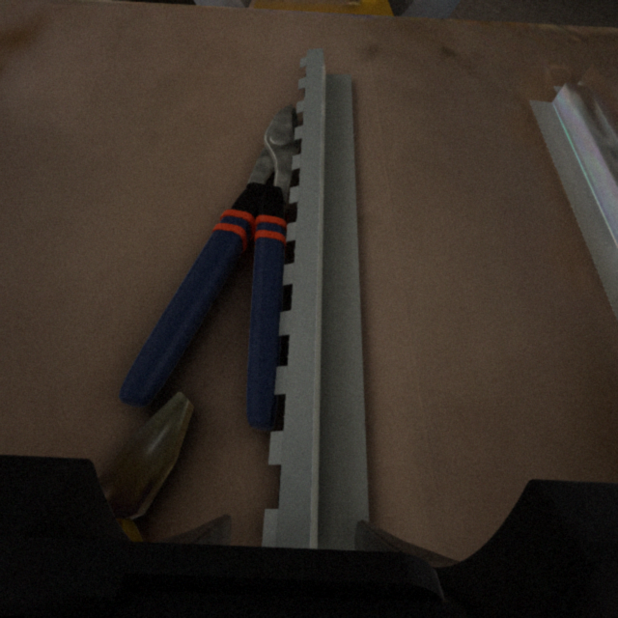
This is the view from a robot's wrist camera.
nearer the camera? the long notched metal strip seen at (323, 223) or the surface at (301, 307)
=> The surface at (301, 307) is nearer.
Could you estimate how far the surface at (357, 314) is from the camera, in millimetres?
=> About 230 mm.
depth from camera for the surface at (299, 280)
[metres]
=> I'd estimate 0.218 m.
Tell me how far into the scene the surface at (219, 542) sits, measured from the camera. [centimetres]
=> 12.4 cm or so.
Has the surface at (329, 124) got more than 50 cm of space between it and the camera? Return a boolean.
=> false
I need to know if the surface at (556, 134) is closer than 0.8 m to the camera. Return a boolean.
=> true
